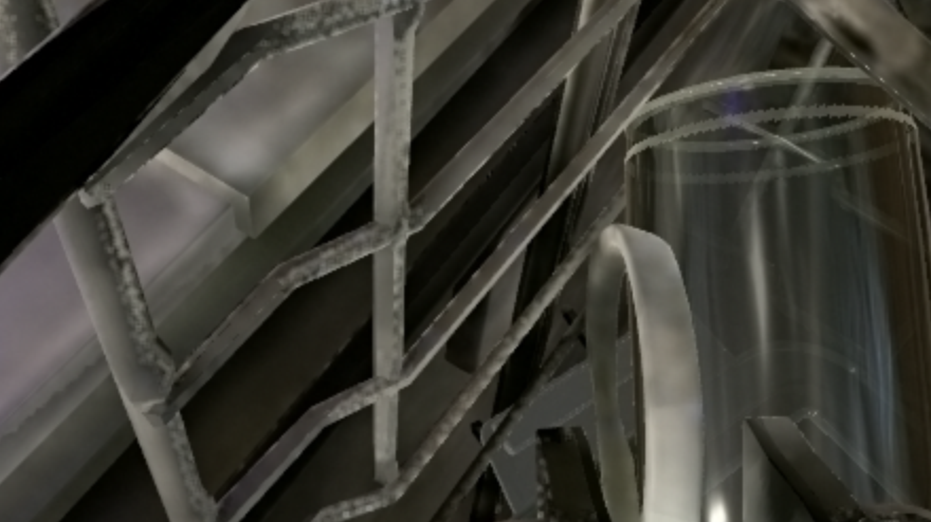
aligned with the ring at (680, 415) within 1.8 cm? Yes
aligned with point (104, 501) within 5 cm? No
tcp to the ring at (680, 415) along the approach axis, how far
Report lengths in centimeters. Still 2.1 cm.
From the tips of the fingers, how far forward along the approach axis is point (104, 501) (centimeters)? It's 5.3 cm.
